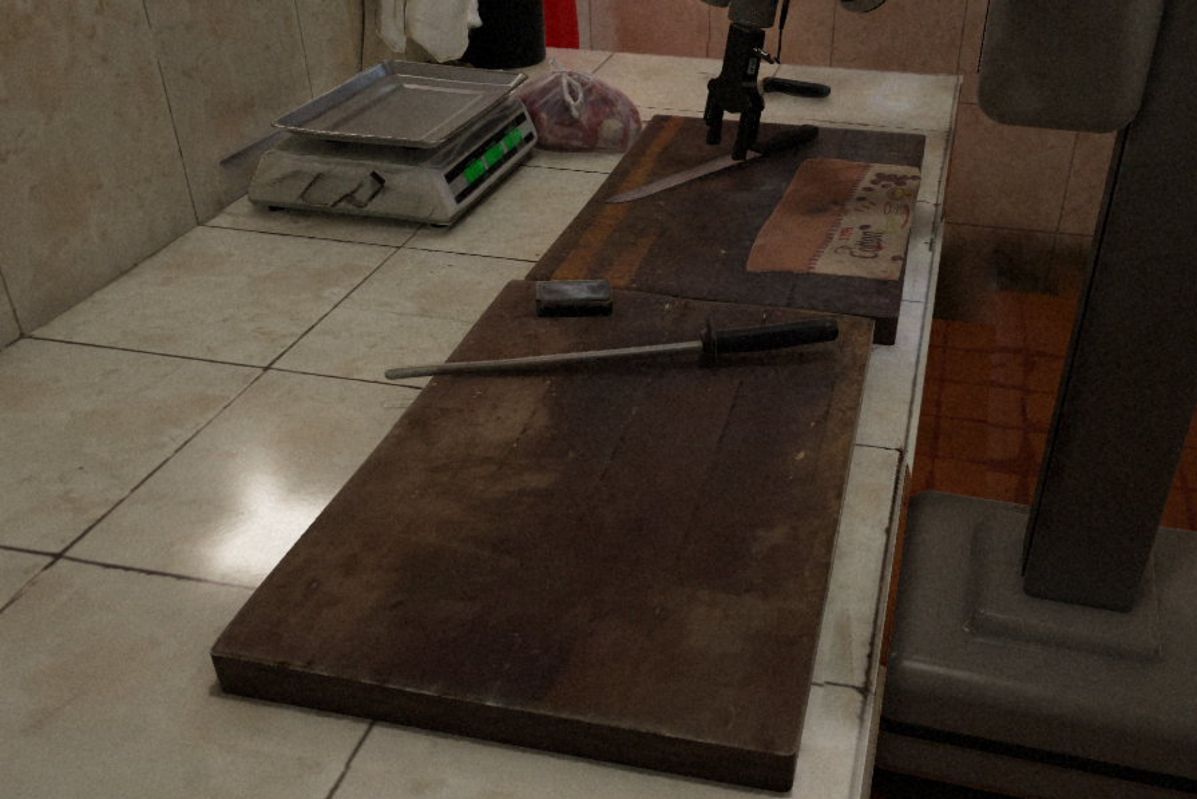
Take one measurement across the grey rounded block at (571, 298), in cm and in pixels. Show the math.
Actual size ~ 7.9 cm
Opposite edges: (534, 298), (612, 298)
Apparent size = 612 - 534 = 78 px
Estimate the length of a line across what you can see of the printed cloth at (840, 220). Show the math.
Actual size ~ 16.9 cm
Opposite edges: (771, 213), (910, 228)
Apparent size = sqrt((910 - 771)**2 + (228 - 213)**2) = 140 px
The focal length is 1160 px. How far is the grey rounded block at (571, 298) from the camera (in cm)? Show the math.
Distance from the camera = focal length * actual size / apparent size = 1160 * 7.9 / 78 = 117.5 cm
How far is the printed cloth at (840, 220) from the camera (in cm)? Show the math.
Distance from the camera = focal length * actual size / apparent size = 1160 * 16.9 / 140 = 140.0 cm
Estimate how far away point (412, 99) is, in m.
1.590
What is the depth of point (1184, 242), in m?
1.385
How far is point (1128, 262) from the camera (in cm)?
141.6
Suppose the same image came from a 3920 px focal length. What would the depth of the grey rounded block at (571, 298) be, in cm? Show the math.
Distance from the camera = focal length * actual size / apparent size = 3920 * 7.9 / 78 = 397.0 cm
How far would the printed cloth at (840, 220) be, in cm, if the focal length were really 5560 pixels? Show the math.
Distance from the camera = focal length * actual size / apparent size = 5560 * 16.9 / 140 = 671.2 cm
